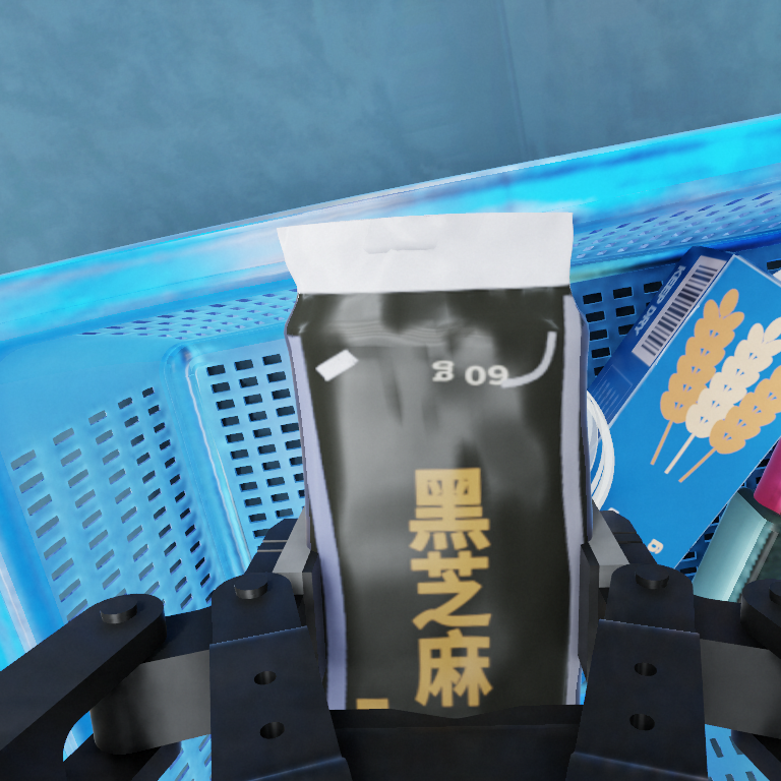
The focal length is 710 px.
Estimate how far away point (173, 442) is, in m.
0.285
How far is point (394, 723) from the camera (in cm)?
8.3
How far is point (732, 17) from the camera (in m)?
0.257
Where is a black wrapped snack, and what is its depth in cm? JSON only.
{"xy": [429, 455], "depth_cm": 11.8}
